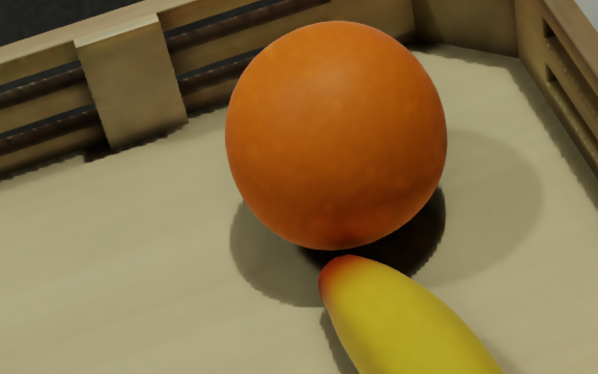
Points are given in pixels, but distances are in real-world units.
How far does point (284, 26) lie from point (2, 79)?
0.329 feet

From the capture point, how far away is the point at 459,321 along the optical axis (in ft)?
1.504

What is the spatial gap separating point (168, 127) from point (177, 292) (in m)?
0.078

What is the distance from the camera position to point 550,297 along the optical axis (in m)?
0.495

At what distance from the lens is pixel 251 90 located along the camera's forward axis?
0.490 m

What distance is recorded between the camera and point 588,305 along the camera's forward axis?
49.1 centimetres

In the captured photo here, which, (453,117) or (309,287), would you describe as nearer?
(309,287)

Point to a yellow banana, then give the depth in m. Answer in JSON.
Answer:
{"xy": [376, 305], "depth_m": 0.465}

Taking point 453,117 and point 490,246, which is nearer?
point 490,246

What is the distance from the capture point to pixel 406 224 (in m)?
0.527

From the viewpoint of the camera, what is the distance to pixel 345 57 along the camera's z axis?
48.3 cm

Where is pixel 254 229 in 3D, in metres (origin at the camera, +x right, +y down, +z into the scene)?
(-0.015, 0.014, 0.536)

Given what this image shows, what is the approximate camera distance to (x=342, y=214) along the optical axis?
1.591 ft

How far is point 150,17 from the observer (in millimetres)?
546

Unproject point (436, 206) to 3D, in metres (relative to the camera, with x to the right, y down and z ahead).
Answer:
(0.046, 0.007, 0.530)

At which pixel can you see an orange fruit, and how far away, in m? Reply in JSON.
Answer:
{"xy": [353, 90], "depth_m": 0.477}

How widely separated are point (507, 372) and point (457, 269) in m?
0.044

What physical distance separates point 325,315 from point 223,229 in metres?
0.054

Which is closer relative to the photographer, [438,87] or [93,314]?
[93,314]
